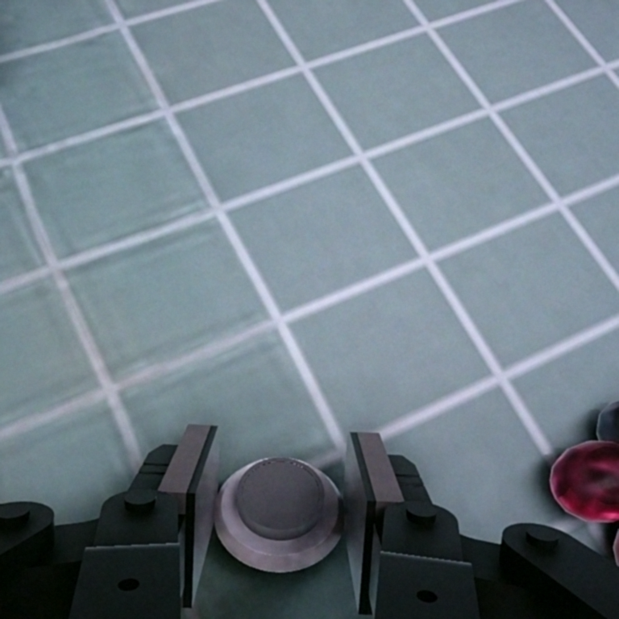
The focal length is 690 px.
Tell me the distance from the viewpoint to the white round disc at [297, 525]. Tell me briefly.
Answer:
14.5 centimetres from the camera.
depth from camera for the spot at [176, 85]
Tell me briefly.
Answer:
Roughly 21.6 centimetres.
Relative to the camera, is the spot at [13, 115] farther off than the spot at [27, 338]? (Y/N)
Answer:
Y
